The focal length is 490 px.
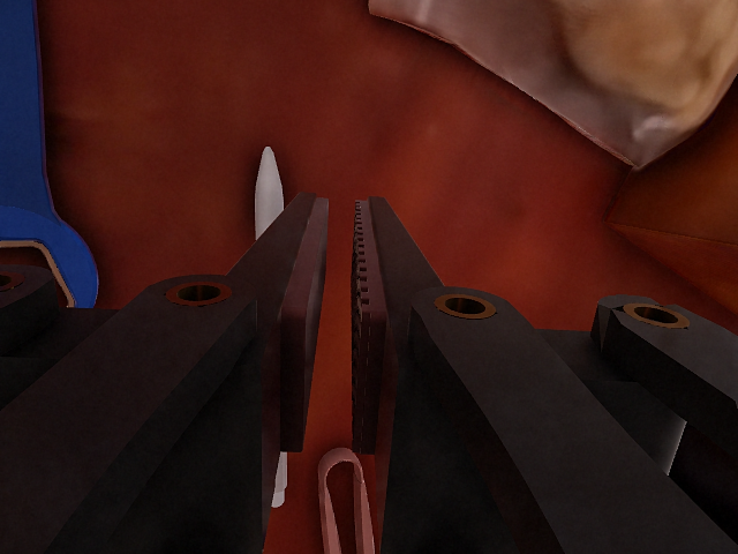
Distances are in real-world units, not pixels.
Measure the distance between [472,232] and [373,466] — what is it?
0.114 metres

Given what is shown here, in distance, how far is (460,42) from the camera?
179 millimetres

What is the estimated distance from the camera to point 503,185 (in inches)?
8.38

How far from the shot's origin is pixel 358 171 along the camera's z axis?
18.8cm

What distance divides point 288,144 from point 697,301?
24.3 centimetres

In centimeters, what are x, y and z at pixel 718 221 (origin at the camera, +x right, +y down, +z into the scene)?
(13.5, -2.2, 19.0)

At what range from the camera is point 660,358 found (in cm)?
4.2

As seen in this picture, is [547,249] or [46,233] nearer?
[46,233]

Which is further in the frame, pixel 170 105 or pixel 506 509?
pixel 170 105

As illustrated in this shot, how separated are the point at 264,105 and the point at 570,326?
17.8 cm

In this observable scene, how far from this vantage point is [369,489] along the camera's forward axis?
225 millimetres

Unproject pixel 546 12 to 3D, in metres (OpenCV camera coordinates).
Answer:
(0.059, -0.088, 0.163)

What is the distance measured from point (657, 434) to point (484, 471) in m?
0.027

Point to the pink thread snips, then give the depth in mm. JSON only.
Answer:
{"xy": [332, 548], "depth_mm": 212}

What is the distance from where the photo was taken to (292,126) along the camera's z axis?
176 mm

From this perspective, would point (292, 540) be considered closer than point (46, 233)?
No

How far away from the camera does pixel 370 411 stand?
0.209 ft

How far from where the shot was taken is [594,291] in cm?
24.6
